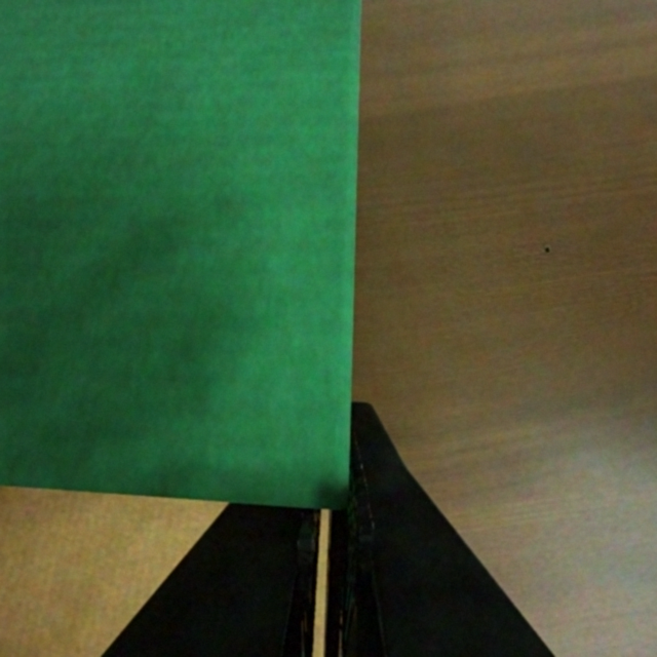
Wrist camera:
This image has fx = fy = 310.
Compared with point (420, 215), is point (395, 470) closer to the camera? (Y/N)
Y
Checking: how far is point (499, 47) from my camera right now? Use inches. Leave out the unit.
10.0
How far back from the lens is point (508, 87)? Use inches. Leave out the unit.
9.6
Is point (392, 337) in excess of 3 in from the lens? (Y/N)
Y
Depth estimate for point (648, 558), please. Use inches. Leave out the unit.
6.2
